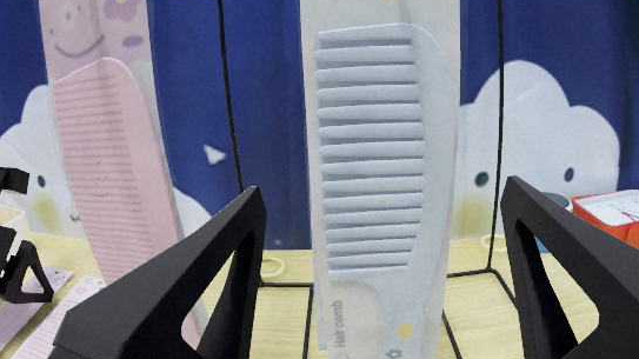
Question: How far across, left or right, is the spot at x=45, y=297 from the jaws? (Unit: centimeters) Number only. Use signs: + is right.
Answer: -34

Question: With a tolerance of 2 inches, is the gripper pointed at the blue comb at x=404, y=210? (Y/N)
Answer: Y

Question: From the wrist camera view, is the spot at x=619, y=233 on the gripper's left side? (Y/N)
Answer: N

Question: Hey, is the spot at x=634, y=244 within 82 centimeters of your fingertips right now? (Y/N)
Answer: Y

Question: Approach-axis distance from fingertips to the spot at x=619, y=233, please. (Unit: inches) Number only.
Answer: 5

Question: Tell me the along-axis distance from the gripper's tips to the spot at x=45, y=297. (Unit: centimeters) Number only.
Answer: 1

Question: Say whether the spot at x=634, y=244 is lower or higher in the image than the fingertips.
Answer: lower

